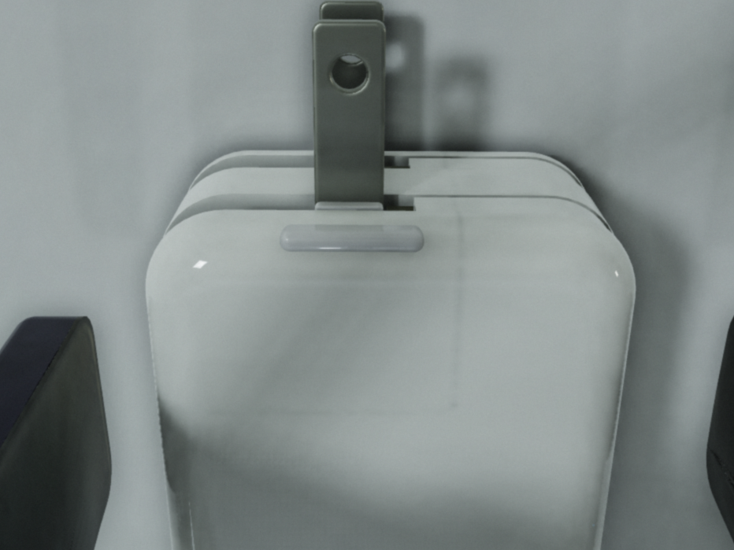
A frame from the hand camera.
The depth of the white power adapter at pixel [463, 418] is 0.086 metres.
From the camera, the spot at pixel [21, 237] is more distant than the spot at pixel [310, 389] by 0.024 metres.
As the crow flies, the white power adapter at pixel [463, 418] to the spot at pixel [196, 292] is 0.027 metres.
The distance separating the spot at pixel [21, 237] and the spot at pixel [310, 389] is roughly 0.045 metres.
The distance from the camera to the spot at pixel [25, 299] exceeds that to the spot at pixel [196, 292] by 0.031 metres.
